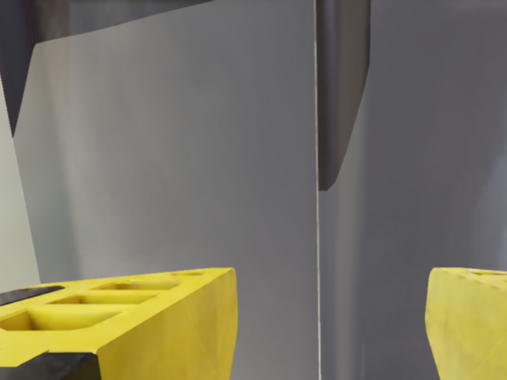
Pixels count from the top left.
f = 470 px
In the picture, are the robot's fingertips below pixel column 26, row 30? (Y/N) Y
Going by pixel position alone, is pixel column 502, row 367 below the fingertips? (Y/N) Y
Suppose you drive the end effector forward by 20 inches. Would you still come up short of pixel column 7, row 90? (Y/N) N
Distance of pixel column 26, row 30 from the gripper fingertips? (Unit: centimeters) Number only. 32.0
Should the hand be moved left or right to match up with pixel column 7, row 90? left
